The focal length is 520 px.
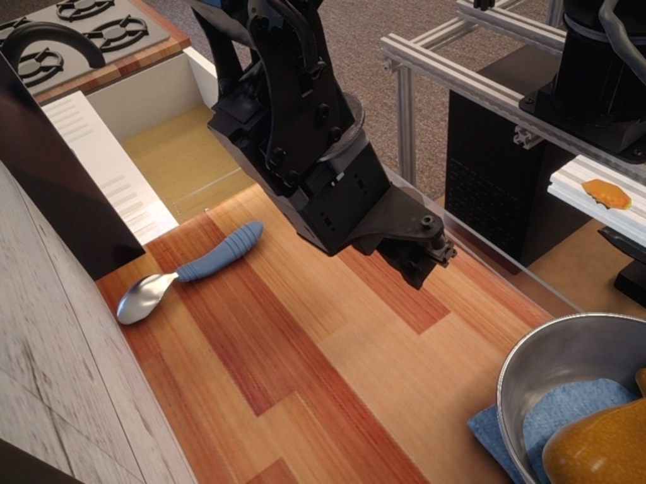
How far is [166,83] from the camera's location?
712 mm

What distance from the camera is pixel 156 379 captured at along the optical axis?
35.7 cm

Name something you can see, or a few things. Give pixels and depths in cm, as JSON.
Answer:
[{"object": "blue handled metal spoon", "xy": [214, 261], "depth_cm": 41.0}, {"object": "silver metal pan", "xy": [544, 358], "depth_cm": 29.4}]

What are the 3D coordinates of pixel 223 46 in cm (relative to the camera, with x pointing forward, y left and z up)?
(19.6, 3.8, 7.4)

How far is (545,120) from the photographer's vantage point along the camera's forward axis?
1.609 feet

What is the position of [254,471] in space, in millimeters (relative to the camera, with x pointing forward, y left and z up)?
(305, 40, -136)

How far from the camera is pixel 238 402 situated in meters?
0.336

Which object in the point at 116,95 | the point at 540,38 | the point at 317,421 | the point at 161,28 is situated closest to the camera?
the point at 317,421

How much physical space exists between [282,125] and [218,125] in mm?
26

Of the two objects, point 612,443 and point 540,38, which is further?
point 540,38

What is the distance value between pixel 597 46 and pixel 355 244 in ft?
0.848

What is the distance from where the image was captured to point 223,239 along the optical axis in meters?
0.438

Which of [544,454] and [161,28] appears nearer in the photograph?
[544,454]

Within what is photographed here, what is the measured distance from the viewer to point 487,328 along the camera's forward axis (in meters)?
0.346

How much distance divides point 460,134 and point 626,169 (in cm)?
29.4

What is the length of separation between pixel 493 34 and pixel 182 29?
3.722ft

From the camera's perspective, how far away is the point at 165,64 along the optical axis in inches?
27.41

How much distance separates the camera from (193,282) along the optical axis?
1.348 feet
